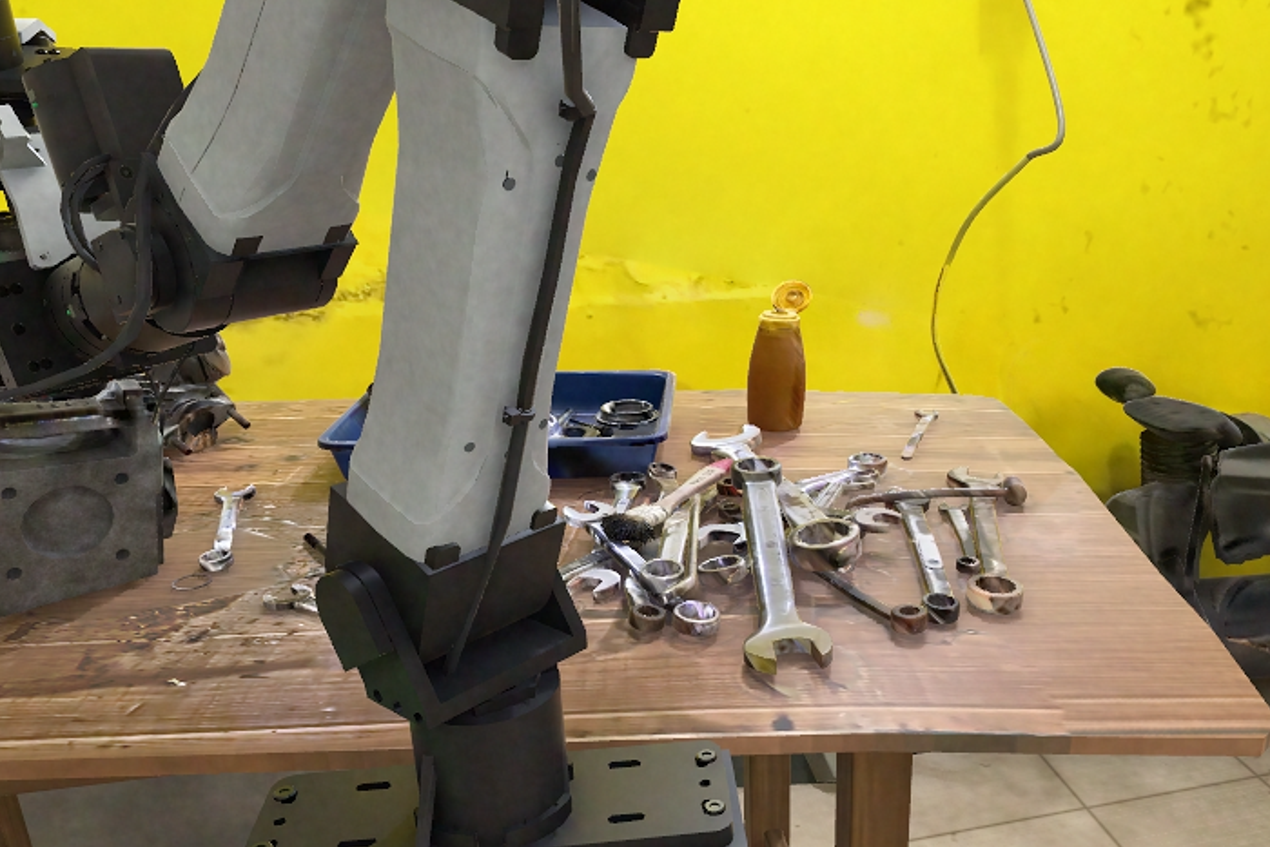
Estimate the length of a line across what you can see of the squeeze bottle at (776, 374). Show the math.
True size ≈ 14.7 cm
Opposite edges: (773, 431), (783, 281)
Apparent size = √((783 − 773)² + (431 − 281)²) = 150 px
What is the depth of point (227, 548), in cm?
79.2
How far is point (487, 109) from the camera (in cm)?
33.0
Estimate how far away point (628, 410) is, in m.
1.072
